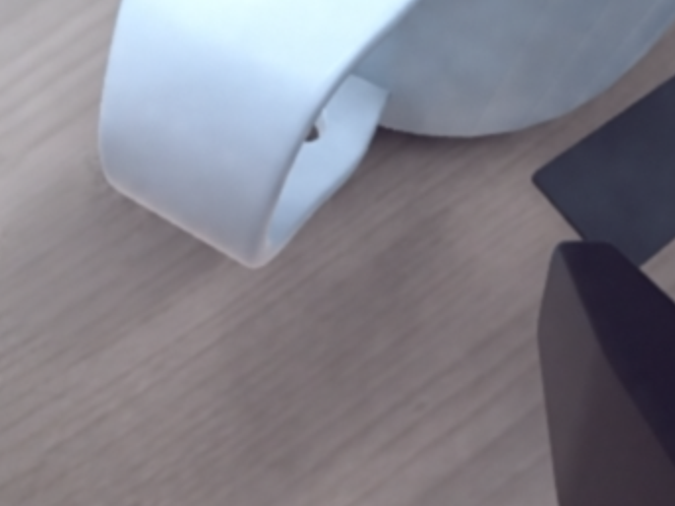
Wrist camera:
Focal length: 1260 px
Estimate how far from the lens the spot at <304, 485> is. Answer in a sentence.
Along the camera's viewing axis, the spot at <304, 485> is 190 millimetres out.
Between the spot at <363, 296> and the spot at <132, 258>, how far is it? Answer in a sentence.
A straight line from the spot at <132, 258> to the spot at <363, 296> would be 37 millimetres long.
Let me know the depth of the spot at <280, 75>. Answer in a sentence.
From where the picture was taken, the spot at <280, 75> is about 113 millimetres away.
